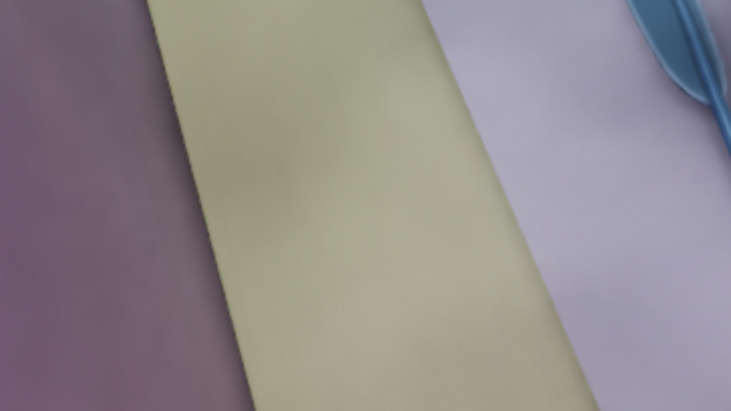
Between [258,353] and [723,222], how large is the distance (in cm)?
20.2

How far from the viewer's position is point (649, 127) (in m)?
0.52

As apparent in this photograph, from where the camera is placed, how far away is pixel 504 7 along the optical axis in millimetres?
552

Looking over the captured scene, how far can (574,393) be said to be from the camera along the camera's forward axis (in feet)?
1.59

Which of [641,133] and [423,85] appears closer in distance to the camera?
[641,133]

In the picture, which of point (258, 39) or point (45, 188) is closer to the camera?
point (45, 188)

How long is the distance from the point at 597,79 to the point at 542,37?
33 mm

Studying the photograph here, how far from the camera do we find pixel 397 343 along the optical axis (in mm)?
508

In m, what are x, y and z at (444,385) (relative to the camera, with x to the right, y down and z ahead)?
(0.032, 0.075, 0.497)

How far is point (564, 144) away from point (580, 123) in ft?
0.04

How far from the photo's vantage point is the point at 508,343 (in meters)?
0.50

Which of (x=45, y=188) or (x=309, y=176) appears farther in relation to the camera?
(x=309, y=176)

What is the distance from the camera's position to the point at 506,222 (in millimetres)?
518

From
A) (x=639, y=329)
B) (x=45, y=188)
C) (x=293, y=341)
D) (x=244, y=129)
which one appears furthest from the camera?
(x=244, y=129)

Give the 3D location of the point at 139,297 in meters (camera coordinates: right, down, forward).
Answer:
(-0.082, 0.033, 0.433)

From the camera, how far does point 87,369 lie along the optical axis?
368 mm

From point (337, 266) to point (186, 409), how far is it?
11.6 centimetres

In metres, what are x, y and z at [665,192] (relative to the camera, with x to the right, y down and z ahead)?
(0.124, -0.005, 0.504)

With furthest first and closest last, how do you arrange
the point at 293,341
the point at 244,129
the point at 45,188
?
the point at 244,129
the point at 293,341
the point at 45,188

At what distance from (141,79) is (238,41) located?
0.184ft

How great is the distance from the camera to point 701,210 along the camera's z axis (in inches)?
19.60

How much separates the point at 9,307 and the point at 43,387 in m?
0.03

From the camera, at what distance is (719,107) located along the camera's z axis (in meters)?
0.51
